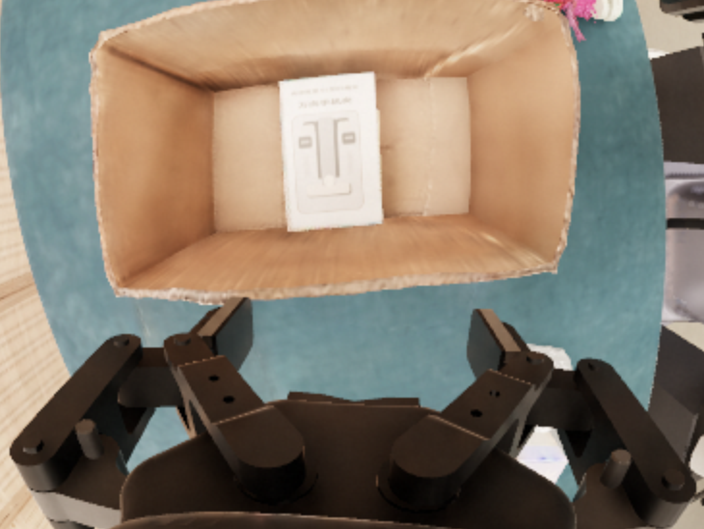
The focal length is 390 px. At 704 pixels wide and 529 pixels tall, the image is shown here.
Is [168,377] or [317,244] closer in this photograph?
[168,377]

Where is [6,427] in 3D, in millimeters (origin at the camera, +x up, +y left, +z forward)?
(-446, 919, 700)

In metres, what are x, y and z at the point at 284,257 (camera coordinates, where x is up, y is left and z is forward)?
(0.004, 0.037, 0.214)

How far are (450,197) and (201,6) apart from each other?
236mm

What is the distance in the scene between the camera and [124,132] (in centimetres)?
17.7

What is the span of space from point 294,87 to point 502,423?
0.839ft

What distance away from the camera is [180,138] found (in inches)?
9.53

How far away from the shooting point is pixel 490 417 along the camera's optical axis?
0.071 m

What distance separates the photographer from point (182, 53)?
0.192m

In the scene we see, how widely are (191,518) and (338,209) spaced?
260 mm

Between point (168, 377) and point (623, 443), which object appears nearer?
point (623, 443)

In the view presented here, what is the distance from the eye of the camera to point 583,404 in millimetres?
93

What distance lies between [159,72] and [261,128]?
0.108 m

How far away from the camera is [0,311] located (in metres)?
0.735

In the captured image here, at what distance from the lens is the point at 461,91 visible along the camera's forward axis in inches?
11.38

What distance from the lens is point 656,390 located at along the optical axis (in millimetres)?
491

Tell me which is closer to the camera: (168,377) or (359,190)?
(168,377)
